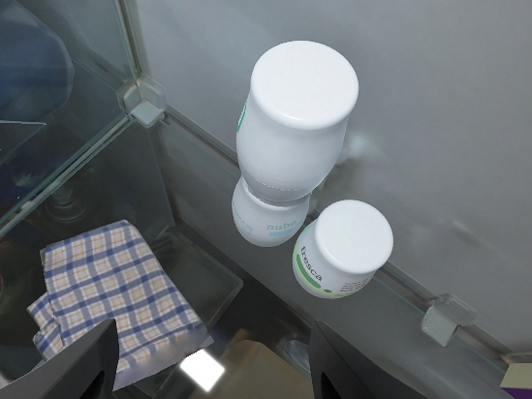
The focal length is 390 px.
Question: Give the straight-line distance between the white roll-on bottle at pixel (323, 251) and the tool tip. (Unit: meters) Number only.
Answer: 0.122

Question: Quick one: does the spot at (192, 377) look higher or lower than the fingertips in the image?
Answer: Lower.

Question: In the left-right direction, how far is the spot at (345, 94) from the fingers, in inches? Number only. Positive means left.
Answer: -2.1

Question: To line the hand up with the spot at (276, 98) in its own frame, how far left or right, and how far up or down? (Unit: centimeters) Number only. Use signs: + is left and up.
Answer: (-2.5, 5.9)

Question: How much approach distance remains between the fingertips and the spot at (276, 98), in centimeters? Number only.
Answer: 7.3

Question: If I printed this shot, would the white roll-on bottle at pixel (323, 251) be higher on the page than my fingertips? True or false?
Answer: True.

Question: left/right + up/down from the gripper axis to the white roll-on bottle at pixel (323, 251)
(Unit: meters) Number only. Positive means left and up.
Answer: (-0.060, -0.031)

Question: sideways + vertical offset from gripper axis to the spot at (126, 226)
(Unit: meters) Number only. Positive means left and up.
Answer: (0.072, -0.053)

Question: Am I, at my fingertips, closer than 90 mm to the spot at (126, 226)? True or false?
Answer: False.

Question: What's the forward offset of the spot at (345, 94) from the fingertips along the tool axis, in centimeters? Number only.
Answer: 7.5

